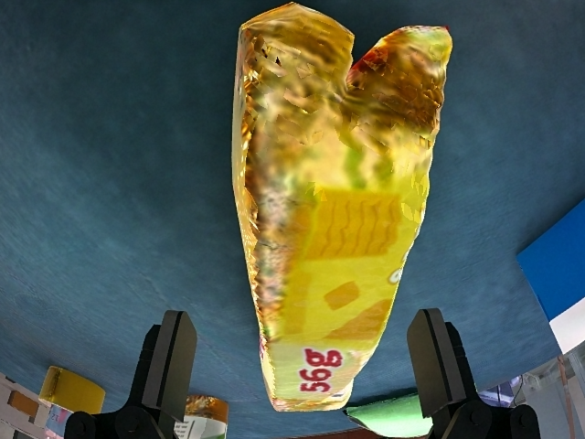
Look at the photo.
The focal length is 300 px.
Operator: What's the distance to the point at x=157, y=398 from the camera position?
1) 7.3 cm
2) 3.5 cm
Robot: 1) 7.3 cm
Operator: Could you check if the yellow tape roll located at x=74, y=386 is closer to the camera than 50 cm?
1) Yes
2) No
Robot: 1) Yes
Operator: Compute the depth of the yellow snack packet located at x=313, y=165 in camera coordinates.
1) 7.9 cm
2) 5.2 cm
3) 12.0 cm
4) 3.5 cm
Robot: 2) 5.2 cm
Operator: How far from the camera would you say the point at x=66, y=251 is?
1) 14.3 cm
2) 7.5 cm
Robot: 1) 14.3 cm
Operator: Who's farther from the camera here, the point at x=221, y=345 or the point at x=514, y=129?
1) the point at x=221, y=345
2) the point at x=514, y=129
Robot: 1) the point at x=221, y=345
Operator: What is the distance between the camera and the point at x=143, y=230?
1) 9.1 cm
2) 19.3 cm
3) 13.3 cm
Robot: 3) 13.3 cm
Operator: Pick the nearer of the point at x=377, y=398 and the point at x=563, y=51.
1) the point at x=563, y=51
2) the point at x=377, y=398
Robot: 1) the point at x=563, y=51
